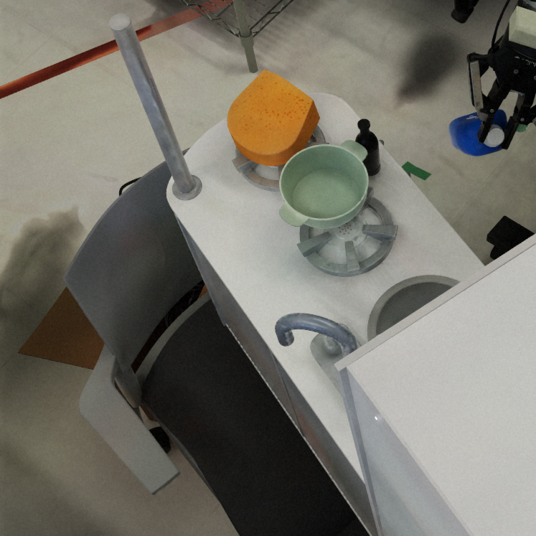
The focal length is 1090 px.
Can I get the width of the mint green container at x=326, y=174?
0.12 metres
